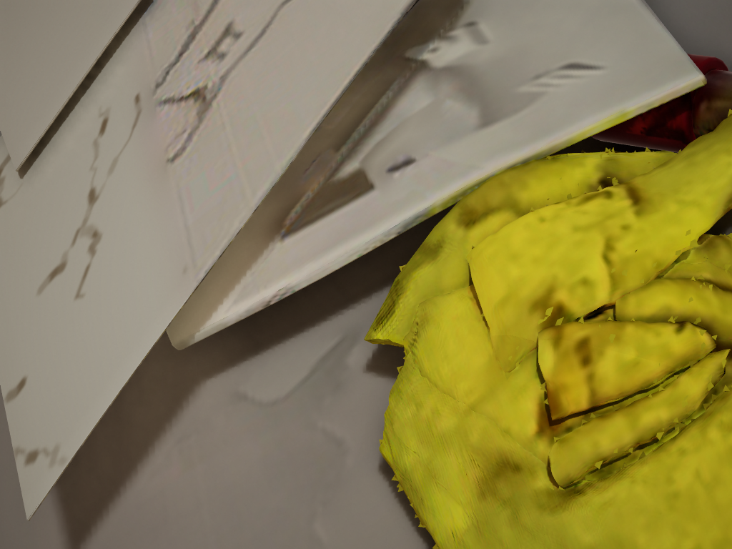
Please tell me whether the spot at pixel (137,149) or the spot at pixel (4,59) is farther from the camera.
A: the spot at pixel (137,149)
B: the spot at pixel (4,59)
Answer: B
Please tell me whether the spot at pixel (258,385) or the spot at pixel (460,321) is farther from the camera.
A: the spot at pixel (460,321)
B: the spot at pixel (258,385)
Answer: B
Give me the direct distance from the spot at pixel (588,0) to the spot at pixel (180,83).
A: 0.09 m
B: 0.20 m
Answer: A
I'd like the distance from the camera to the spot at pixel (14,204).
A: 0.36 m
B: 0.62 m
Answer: A
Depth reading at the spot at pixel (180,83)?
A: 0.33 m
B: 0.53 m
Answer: A
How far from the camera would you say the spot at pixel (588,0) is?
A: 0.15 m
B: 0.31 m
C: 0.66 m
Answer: B
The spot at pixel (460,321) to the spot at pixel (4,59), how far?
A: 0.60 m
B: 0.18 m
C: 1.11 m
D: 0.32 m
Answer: B
